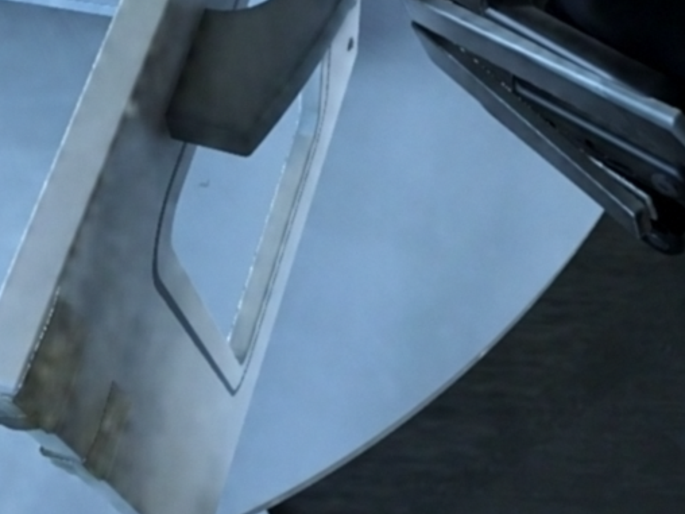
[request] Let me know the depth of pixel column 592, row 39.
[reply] 18.1 centimetres
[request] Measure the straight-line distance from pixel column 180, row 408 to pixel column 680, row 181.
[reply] 16.7 centimetres
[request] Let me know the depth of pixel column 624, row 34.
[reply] 17.7 centimetres
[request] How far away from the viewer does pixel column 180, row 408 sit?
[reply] 31.2 centimetres
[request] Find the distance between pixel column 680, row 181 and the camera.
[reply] 19.7 centimetres
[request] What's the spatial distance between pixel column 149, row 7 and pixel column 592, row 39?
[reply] 7.9 centimetres
